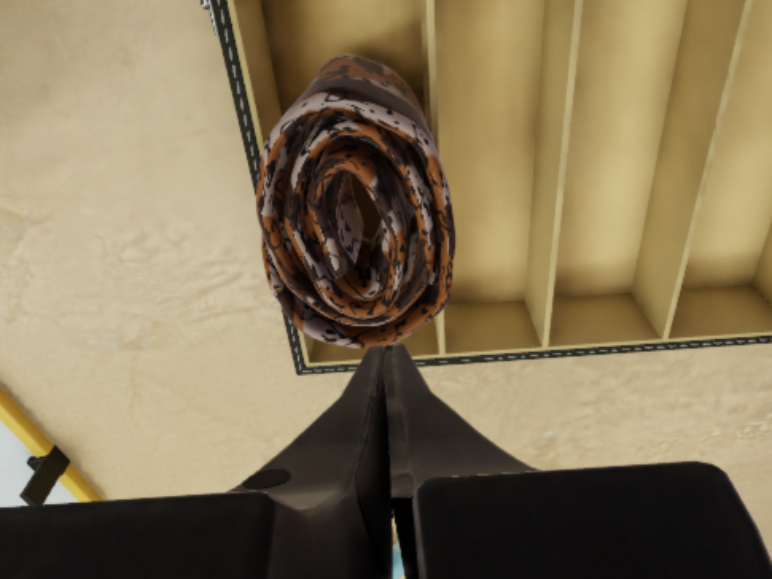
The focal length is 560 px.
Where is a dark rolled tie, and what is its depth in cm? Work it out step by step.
Location: (317, 215)
Endpoints: (256, 214), (448, 189)
Size in pixels = sqrt((448 - 256)^2 + (214 - 189)^2) = 194 px
Real size ≈ 6.7 cm
Distance = focal length * real size / size in pixels = 560 * 6.7 / 194 = 19.3 cm
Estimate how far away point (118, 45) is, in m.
0.23
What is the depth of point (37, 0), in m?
0.23
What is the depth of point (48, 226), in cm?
28.0
